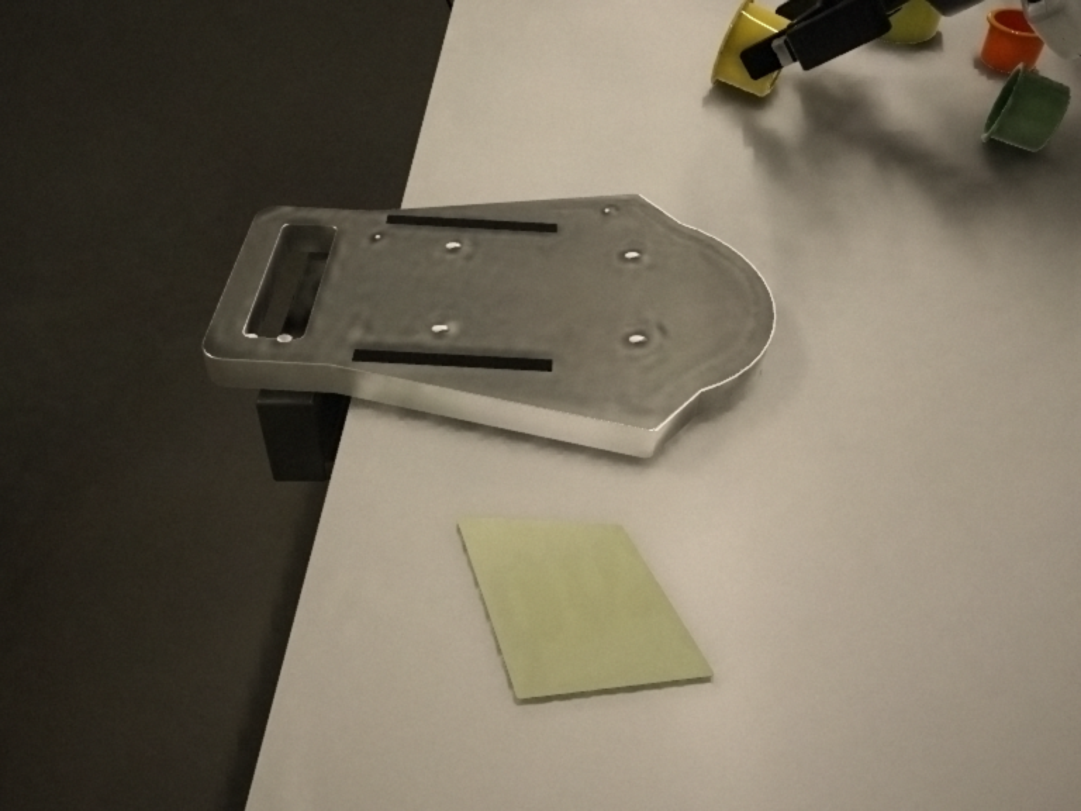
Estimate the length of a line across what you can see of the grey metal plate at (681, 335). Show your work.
True size ≈ 28.2 cm
Edge pixels: (201, 346), (774, 327)
Size in the image = sqrt((774 - 201)^2 + (346 - 327)^2) = 573 px
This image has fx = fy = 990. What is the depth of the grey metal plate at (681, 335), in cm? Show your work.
Depth = focal length * true size / size in the image = 990 * 28.2 / 573 = 48.7 cm
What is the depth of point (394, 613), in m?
0.40
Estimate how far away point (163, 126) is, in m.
1.83
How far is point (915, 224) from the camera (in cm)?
60.8
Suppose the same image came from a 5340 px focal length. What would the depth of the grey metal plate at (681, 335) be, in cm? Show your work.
Depth = focal length * true size / size in the image = 5340 * 28.2 / 573 = 262.8 cm
